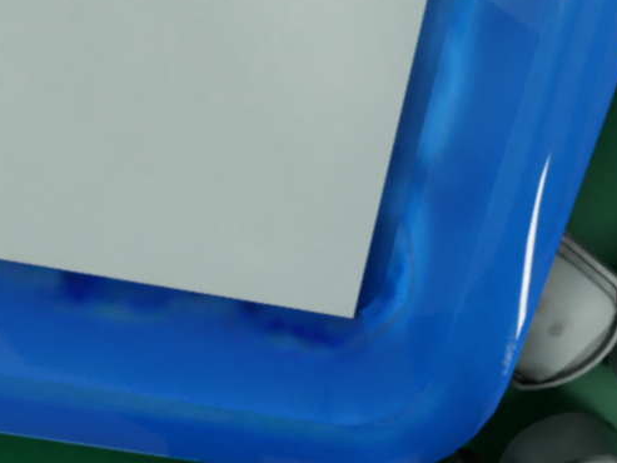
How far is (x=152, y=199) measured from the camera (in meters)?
0.085

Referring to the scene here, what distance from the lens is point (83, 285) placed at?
0.090 m

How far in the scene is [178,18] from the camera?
76 millimetres

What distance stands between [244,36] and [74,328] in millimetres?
51

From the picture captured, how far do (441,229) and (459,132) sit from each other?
14 millimetres

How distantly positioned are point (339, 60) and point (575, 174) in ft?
0.119

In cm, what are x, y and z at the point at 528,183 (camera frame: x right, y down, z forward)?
(2.6, -0.6, 6.1)

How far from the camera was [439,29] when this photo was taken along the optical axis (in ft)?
0.249

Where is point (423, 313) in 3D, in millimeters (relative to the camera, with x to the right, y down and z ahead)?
(17, 12, 77)

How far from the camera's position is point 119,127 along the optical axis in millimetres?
81

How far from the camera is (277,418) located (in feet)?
0.247

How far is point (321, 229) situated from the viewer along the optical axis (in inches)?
3.36

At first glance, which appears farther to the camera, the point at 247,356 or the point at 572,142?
the point at 247,356

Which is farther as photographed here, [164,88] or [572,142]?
[164,88]

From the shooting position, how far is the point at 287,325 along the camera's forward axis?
3.52 inches

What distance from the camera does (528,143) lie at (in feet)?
0.195

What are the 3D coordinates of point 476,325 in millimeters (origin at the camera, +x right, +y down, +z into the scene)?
(22, 12, 67)

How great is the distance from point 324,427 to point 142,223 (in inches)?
1.69

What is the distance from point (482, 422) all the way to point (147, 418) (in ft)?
0.154

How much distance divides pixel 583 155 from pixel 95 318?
7.4cm
